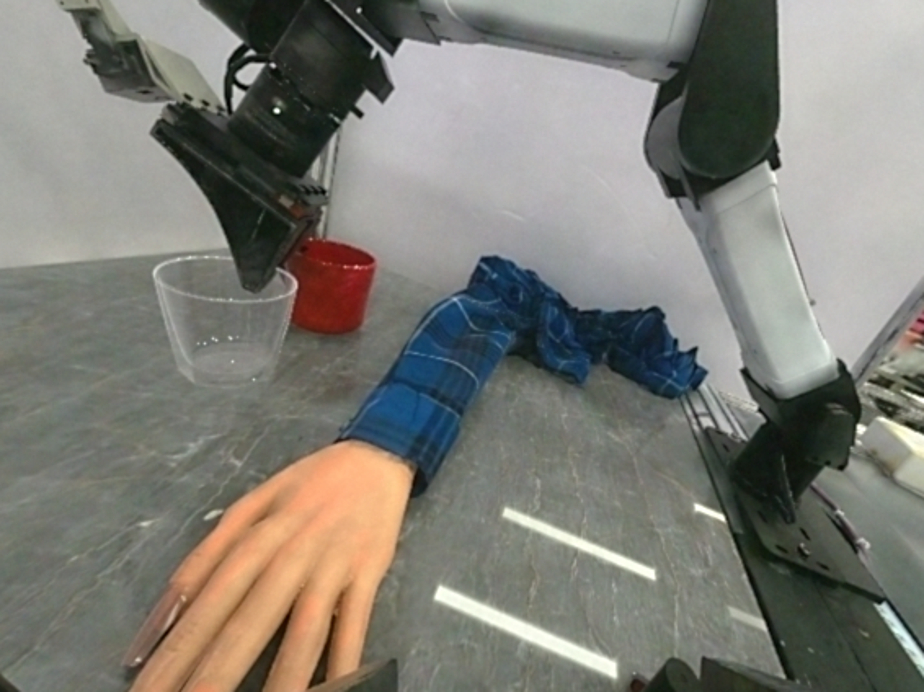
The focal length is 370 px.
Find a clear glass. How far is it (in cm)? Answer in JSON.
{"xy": [234, 354], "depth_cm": 27.9}
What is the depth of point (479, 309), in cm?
44.4
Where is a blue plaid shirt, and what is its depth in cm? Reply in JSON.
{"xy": [647, 346], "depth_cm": 58.1}
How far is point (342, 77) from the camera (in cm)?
26.6
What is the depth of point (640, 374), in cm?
57.4
